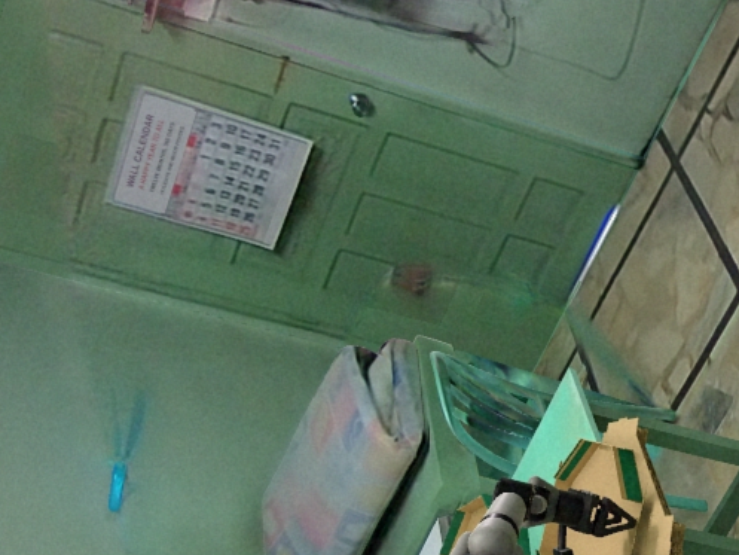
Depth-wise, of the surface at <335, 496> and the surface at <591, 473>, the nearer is the surface at <591, 473>.
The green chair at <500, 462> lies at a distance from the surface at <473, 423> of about 0.12 metres.
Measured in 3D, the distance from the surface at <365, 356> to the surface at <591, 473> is 1.21 metres.
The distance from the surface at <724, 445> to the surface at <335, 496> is 1.05 metres.
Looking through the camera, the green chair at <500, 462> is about 3.50 metres away.
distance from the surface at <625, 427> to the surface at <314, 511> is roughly 1.27 metres
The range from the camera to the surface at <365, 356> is 3.72 metres.
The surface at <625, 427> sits 2.52 metres from the camera.
